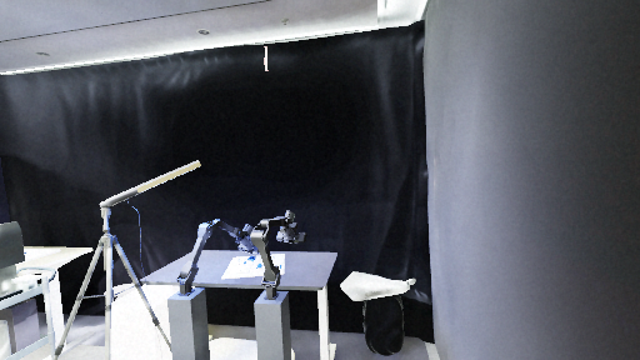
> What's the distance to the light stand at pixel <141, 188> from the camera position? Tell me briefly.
I'd say 167 cm.
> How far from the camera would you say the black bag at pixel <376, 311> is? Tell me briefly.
Around 213 cm.
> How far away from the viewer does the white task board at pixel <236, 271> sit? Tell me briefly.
Maybe 187 cm.
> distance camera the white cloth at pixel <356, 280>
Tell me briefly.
Somewhere near 215 cm.
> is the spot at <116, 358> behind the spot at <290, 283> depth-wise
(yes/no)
Yes
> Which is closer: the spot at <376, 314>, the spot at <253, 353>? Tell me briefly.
Going with the spot at <253, 353>.
